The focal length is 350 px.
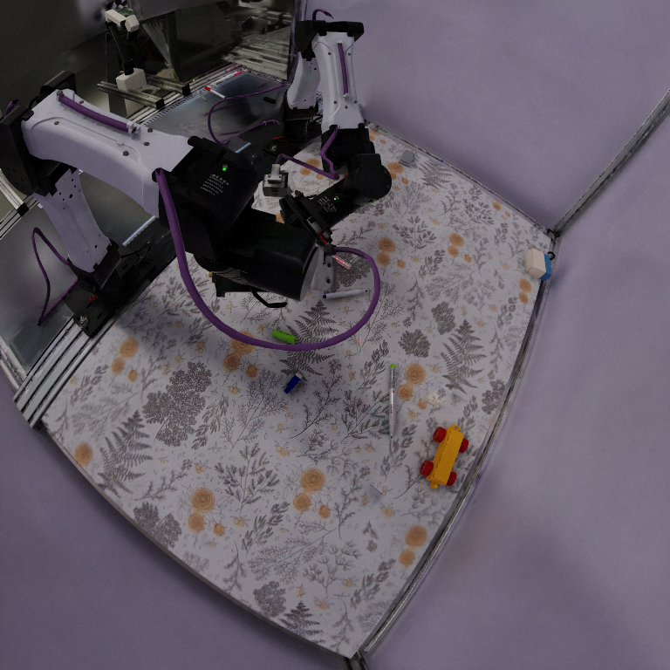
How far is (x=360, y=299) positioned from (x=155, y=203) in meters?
0.467

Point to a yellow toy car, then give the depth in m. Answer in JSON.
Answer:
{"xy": [438, 468], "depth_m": 0.527}

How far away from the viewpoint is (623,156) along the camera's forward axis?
577 mm

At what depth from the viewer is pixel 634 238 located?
0.461m

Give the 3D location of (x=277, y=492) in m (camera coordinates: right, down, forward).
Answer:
(-0.091, 0.251, 0.512)

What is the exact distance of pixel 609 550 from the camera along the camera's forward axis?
0.216 meters

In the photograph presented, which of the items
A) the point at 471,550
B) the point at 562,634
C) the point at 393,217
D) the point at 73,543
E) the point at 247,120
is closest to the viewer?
the point at 562,634

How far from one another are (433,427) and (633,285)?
0.432m

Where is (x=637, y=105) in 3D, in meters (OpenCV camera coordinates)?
(0.718, -0.546, 0.469)

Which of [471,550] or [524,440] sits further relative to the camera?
[524,440]

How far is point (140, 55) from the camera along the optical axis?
2.237 feet

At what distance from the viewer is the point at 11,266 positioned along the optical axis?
58.1 centimetres

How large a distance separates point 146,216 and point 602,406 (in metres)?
0.923

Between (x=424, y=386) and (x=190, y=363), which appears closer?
(x=190, y=363)

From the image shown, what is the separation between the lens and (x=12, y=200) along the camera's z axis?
0.622 m

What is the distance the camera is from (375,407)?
23.20 inches

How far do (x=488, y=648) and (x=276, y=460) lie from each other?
0.417 metres

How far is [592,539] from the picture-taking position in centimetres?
24.8
